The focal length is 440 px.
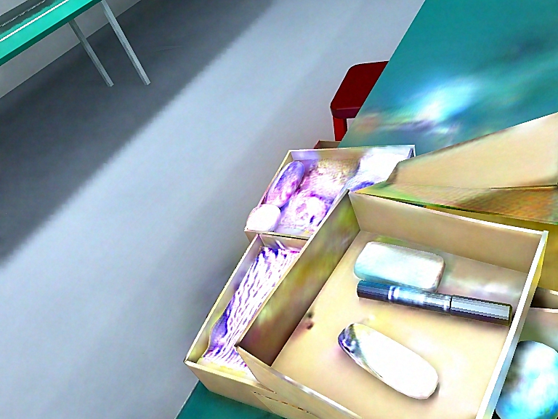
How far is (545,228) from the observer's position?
516mm

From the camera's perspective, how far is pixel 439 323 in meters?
0.404

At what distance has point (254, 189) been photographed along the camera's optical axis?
6.569 ft

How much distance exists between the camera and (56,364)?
5.292 ft

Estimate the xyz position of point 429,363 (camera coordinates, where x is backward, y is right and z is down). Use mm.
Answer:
(-365, 124, 127)

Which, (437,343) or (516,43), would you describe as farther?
(516,43)

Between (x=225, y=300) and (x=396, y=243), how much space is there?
207 millimetres

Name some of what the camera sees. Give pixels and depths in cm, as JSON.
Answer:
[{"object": "black marker pen", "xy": [384, 292], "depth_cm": 42.7}]

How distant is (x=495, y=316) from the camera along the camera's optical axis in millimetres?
378

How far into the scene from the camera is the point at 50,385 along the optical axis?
1.548m

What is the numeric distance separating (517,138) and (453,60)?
0.451m

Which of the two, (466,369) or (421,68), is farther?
(421,68)

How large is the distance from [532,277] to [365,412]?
0.172 m

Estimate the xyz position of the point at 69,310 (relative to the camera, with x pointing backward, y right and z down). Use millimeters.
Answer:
(-1799, -856, 414)

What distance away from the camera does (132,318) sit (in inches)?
65.35

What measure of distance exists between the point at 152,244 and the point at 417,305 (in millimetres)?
1681

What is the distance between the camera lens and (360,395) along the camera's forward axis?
37.9 centimetres

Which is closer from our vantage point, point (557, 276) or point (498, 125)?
point (557, 276)
